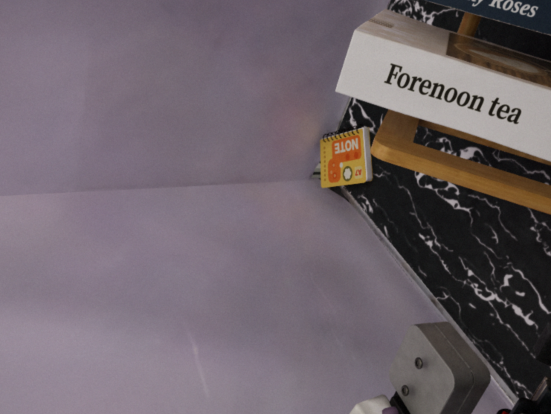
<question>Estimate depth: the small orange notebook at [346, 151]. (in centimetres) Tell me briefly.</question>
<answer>Around 81.3 cm.</answer>
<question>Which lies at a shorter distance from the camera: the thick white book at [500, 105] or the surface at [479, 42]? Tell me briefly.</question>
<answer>Closer: the thick white book at [500, 105]</answer>
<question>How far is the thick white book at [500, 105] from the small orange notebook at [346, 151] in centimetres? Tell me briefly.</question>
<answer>Close to 47.7 cm.</answer>
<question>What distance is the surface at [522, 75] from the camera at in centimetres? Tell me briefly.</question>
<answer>About 34.7 cm.</answer>
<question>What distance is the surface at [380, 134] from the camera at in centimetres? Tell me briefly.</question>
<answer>Looks like 41.6 cm.</answer>
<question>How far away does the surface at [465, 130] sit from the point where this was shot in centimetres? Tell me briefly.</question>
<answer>Depth: 34.9 cm.</answer>
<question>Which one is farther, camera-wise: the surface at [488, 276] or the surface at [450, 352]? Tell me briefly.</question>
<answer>That would be the surface at [488, 276].</answer>
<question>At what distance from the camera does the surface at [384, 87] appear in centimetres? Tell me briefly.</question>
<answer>35.4 cm or so.</answer>
